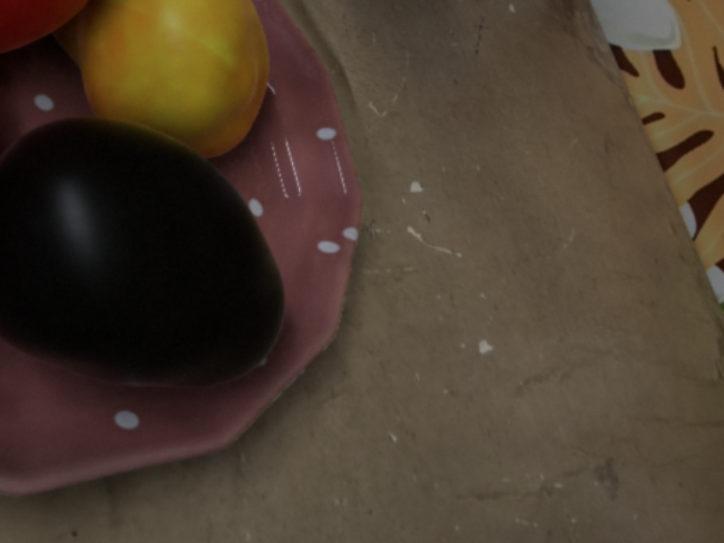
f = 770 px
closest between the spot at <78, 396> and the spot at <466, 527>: spot at <78, 396>
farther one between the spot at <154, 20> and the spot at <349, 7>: spot at <349, 7>
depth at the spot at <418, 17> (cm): 36.2
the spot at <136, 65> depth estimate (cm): 19.1
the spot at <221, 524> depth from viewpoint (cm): 21.7
